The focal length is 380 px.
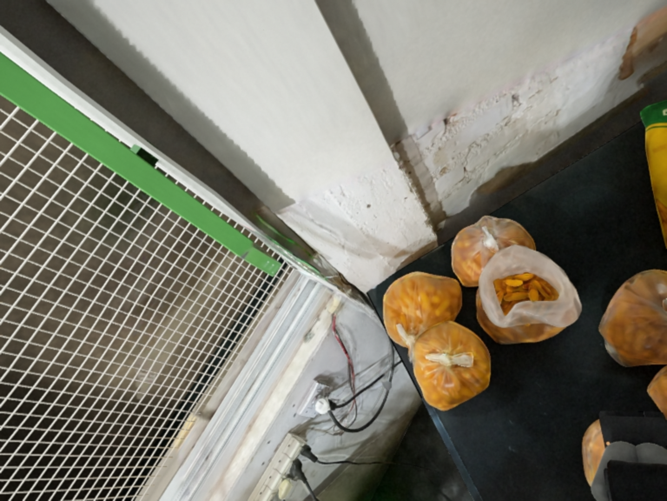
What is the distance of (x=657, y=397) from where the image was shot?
22.68 inches

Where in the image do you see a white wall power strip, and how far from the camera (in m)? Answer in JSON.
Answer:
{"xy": [272, 485], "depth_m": 0.966}

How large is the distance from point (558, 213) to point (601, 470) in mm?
586

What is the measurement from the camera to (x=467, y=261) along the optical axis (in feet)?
2.59

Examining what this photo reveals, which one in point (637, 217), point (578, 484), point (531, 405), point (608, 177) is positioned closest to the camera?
point (578, 484)

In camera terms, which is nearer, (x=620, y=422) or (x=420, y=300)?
(x=620, y=422)

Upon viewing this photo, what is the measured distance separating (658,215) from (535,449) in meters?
0.50

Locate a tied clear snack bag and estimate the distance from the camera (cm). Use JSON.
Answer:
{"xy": [449, 364], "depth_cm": 69.1}

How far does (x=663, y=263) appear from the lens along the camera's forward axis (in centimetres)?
71.1

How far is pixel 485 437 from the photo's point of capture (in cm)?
71.6

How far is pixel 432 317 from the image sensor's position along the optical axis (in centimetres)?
76.7

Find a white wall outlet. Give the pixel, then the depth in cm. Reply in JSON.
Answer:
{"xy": [313, 400], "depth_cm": 102.5}

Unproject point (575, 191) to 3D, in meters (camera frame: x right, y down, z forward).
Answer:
(0.533, -0.129, 0.843)

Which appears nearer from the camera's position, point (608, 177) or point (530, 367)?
point (530, 367)

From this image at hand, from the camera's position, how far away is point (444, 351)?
710mm

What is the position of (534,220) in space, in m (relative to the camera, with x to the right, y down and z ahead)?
(0.449, -0.067, 0.856)

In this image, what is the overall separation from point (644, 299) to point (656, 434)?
0.24 metres

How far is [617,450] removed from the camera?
405mm

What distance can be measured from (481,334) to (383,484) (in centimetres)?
124.3

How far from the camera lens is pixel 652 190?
75.4cm
